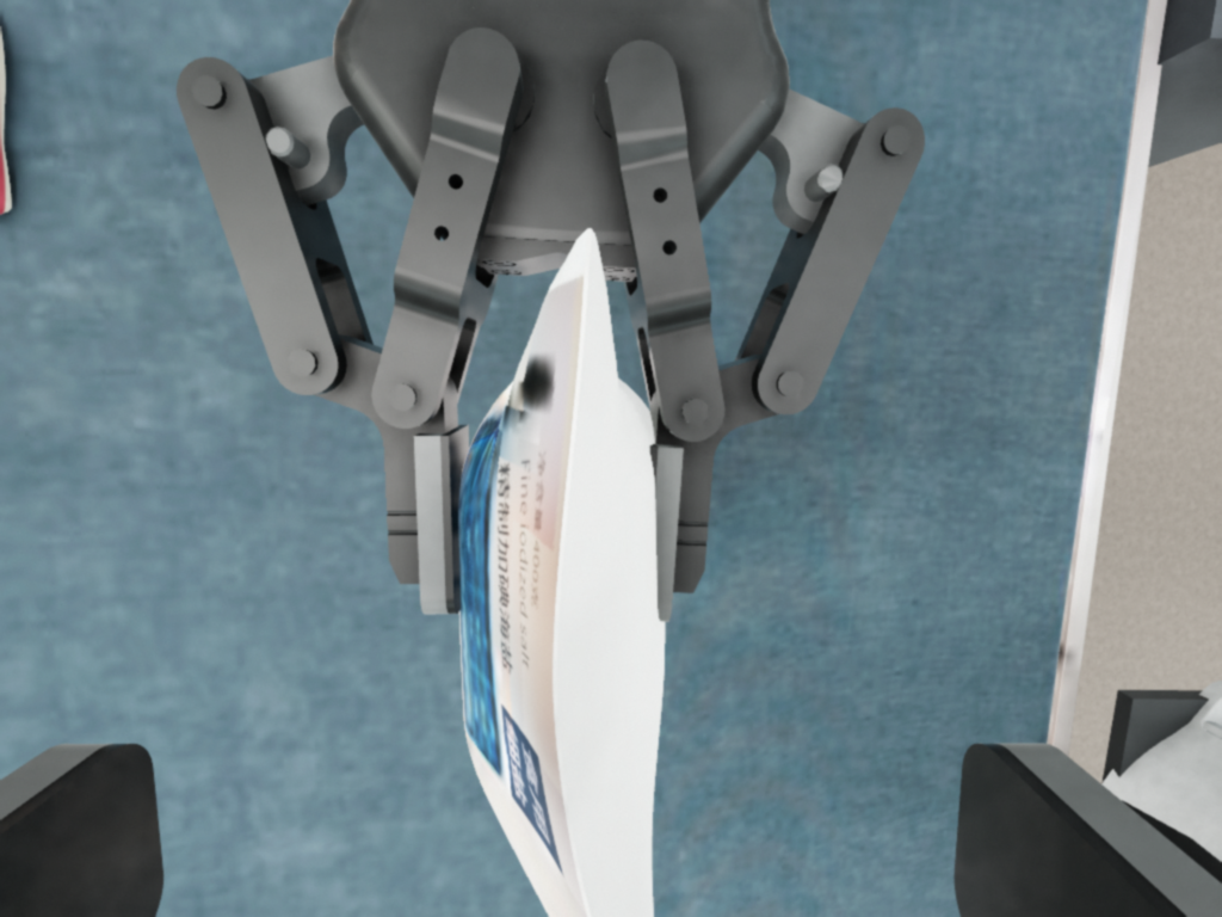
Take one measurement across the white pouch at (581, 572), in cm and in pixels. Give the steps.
Actual size ≈ 3.8 cm
Endpoints: (459, 574), (656, 572)
Apparent size = sqrt((656 - 459)^2 + (574 - 572)^2) = 197 px
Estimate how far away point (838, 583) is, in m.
0.340
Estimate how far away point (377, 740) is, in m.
0.336
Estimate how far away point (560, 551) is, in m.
0.072
